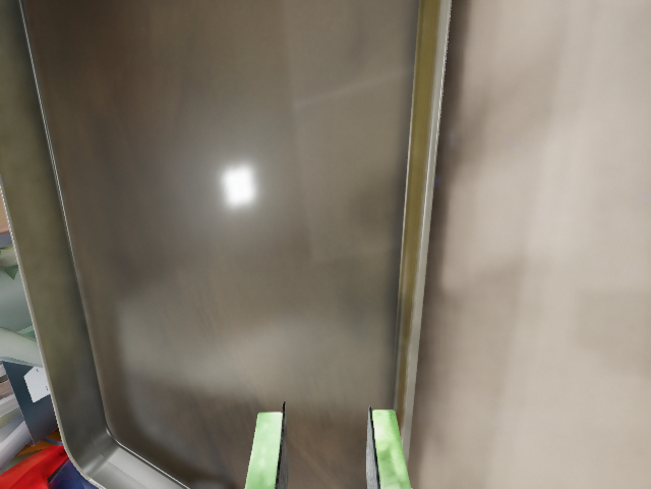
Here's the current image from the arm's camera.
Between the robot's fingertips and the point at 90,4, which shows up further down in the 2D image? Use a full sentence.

In the 2D image, the robot's fingertips appear further down.

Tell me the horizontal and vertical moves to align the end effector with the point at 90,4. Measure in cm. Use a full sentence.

The end effector points straight at the point at 90,4 after shifting 12 centimeters left and 14 centimeters up.

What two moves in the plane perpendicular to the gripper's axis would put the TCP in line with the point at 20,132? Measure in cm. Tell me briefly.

Move the gripper 19 centimeters left and 7 centimeters up.

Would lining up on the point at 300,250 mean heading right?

no

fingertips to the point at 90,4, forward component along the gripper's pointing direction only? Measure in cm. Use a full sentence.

To be level with the point at 90,4, the gripper must still advance 16 centimeters.

